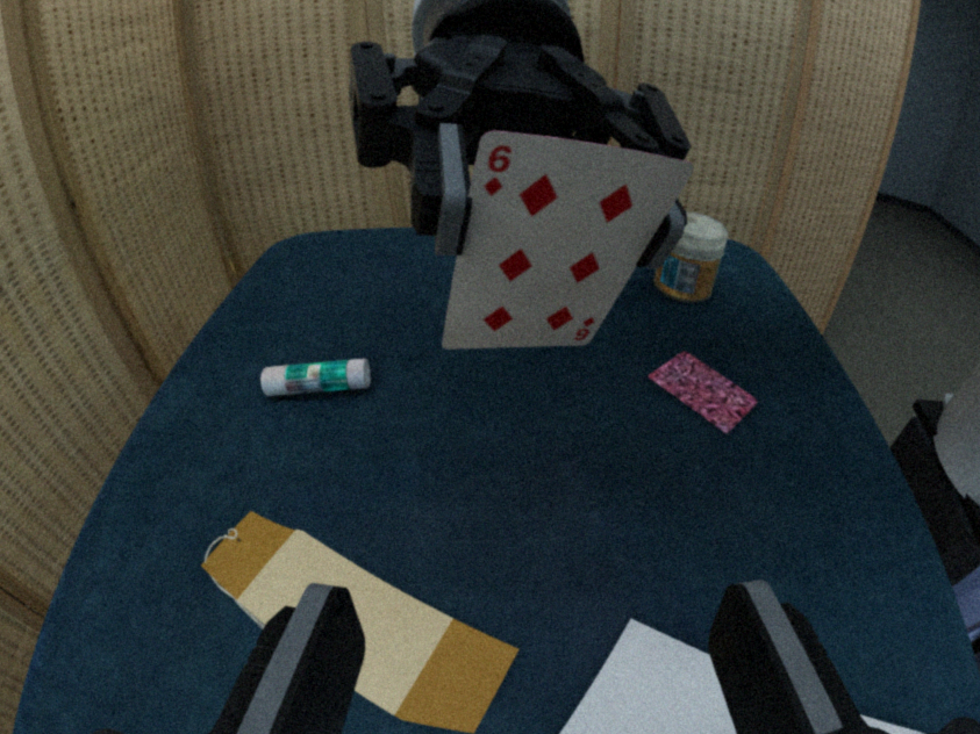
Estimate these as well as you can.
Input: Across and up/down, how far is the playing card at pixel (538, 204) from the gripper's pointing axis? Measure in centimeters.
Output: right by 0.1 centimeters / up by 7.5 centimeters
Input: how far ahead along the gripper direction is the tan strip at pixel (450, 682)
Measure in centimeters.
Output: 8.0 centimeters
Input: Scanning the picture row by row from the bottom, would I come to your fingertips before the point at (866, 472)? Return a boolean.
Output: true
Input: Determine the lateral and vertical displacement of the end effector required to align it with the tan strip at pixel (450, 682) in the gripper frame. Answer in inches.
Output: left by 1.7 inches / down by 6.2 inches
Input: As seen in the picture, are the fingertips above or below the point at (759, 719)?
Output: above
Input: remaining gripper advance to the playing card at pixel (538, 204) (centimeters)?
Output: 6.0 centimeters
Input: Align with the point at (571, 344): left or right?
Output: right
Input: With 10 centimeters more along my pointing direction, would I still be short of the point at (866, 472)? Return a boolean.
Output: true
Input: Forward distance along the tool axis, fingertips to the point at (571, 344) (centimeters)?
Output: 10.9 centimeters
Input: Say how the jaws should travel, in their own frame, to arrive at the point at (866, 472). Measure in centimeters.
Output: right by 28.3 centimeters / down by 11.1 centimeters / forward by 20.3 centimeters
